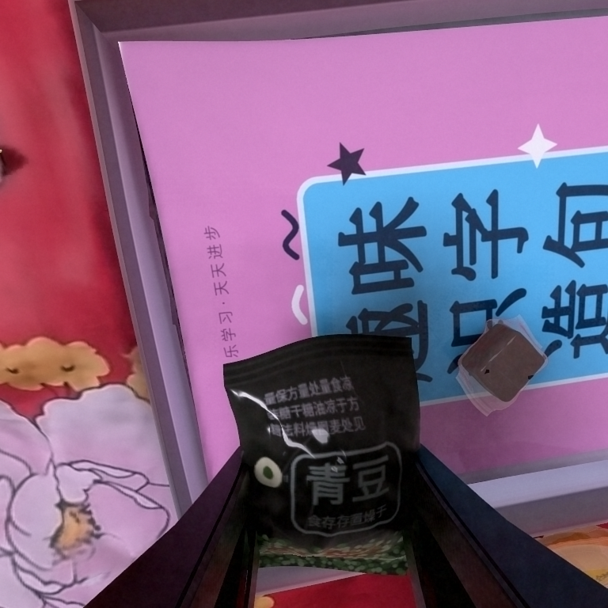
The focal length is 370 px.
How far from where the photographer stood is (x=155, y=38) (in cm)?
13.7

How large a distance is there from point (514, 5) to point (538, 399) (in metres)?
0.18

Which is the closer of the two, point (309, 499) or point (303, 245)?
point (309, 499)

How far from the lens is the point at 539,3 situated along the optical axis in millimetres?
151

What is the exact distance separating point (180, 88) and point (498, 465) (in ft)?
0.76

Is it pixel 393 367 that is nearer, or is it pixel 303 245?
pixel 393 367

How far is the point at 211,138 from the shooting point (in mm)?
146

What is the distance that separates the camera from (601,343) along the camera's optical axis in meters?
0.19

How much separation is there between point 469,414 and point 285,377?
0.453 ft

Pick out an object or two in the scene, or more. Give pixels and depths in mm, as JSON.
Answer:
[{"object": "dark brown wrapped candy", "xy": [499, 359], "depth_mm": 161}, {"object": "black green pea packet", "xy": [332, 454], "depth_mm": 83}]

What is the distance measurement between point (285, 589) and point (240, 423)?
12.0 centimetres

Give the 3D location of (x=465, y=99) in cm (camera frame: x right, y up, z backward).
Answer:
(6.7, 8.5, -15.5)

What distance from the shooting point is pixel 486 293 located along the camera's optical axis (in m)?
0.17

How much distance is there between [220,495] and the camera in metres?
0.07

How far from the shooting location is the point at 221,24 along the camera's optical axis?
0.13 metres

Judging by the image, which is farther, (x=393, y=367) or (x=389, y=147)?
(x=389, y=147)

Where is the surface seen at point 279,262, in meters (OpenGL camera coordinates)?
(-0.011, 0.018, -0.162)

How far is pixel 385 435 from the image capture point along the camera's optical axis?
8.7 centimetres
